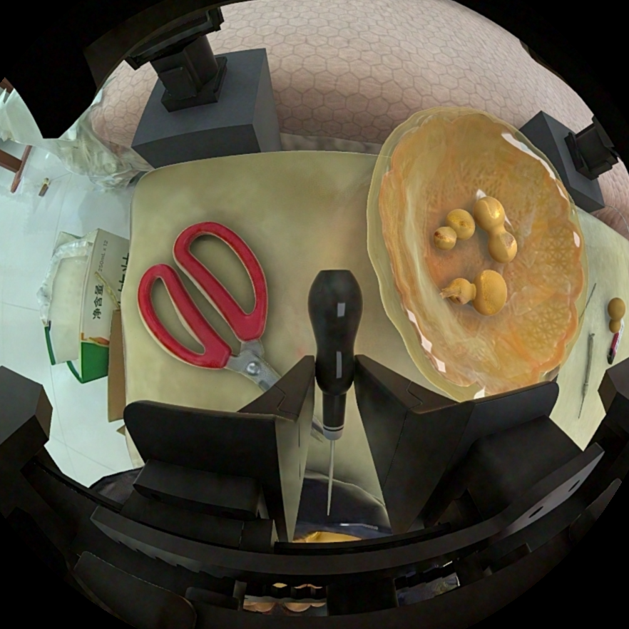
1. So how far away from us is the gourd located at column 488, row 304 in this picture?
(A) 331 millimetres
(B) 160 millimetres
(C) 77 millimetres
B
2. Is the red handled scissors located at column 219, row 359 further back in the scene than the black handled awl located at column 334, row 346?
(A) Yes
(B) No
A
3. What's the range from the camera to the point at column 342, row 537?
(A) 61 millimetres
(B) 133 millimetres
B
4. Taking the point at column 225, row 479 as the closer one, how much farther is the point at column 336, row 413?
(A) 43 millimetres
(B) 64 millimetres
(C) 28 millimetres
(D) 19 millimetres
B
